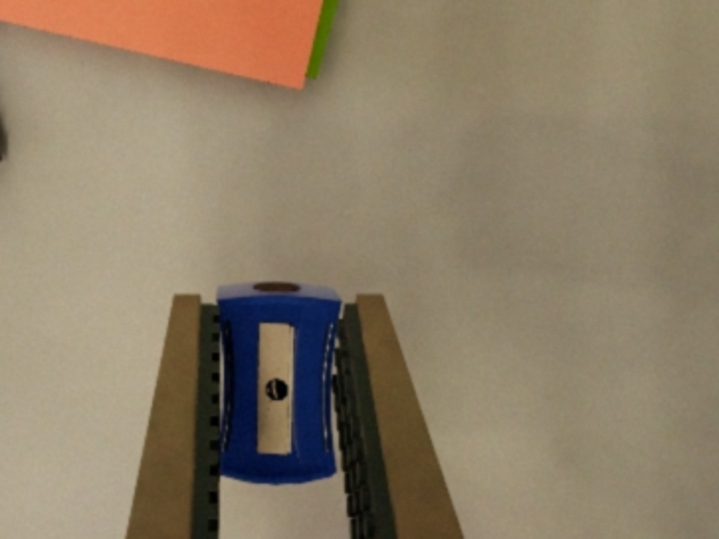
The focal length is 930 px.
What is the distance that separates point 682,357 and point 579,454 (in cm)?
3.4

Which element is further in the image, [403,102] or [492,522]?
[492,522]

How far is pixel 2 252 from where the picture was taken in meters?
0.212

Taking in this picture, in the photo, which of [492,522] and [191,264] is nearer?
[191,264]

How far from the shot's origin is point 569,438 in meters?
0.239

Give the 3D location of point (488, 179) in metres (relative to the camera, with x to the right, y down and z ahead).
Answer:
(0.030, -0.021, 0.225)

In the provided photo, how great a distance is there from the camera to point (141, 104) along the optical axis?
211mm

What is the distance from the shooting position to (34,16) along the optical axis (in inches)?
7.79

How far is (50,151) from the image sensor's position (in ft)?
0.687

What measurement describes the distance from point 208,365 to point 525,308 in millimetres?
117

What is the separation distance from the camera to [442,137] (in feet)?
0.728

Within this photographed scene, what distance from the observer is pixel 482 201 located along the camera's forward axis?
226 mm

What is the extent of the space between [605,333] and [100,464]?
127 mm

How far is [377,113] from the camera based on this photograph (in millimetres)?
219

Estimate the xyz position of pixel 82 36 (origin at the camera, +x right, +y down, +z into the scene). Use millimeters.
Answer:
(-62, -52, 200)

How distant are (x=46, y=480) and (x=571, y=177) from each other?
0.481ft

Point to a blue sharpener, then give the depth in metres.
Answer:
(268, 391), 0.150 metres
